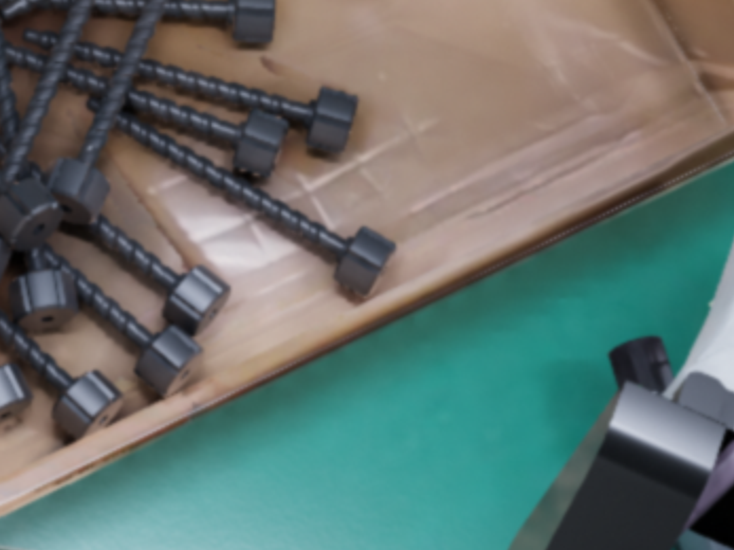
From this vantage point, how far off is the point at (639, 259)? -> approximately 1.42 meters
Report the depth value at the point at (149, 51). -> approximately 1.40 meters
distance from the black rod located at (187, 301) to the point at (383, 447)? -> approximately 0.10 meters
